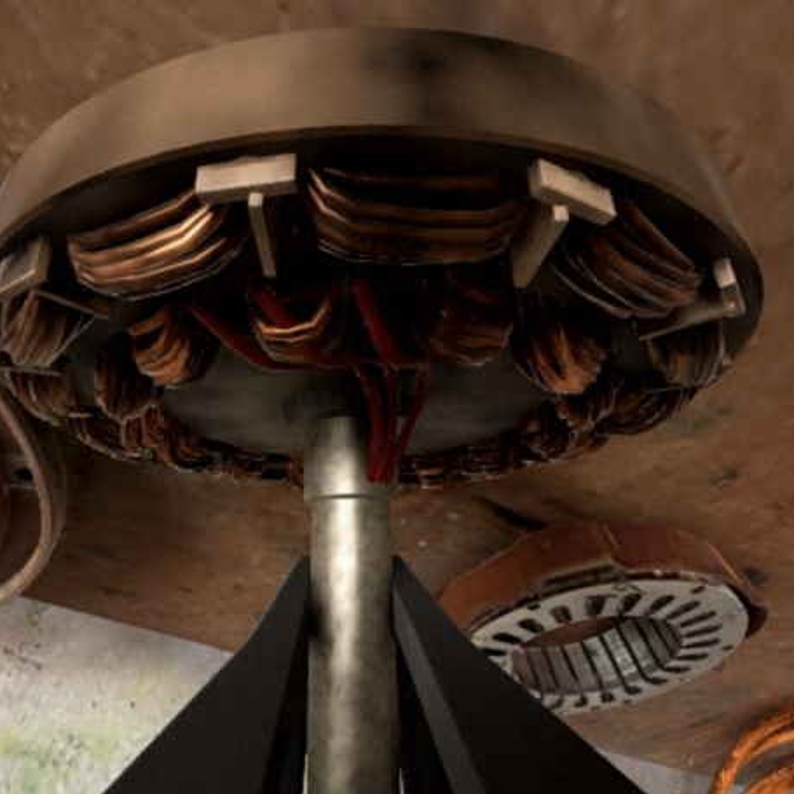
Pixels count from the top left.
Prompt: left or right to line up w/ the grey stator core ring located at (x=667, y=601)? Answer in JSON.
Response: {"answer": "right"}

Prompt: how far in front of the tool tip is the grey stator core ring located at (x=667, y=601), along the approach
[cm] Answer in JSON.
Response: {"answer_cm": 5.7}

